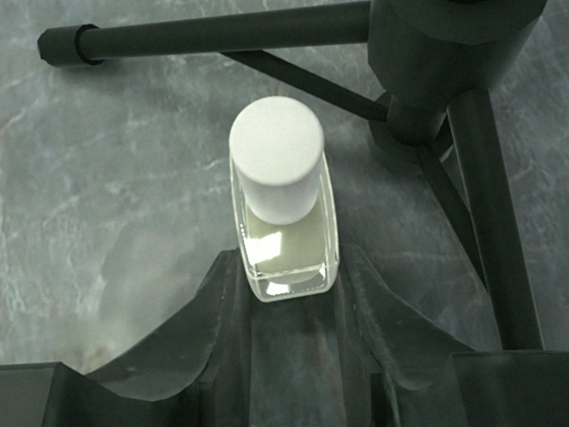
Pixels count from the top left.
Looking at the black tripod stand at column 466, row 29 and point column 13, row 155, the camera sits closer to the black tripod stand at column 466, row 29.
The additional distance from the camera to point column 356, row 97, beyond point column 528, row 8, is 53 millimeters.
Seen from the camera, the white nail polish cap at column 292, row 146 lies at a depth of 98 millimeters.
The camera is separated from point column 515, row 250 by 111 millimeters.
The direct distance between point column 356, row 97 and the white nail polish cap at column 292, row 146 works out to 53 millimeters.
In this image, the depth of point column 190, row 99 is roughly 174 millimeters.
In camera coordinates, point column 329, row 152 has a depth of 167 millimeters.
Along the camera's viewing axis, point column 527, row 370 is 33 millimeters out.
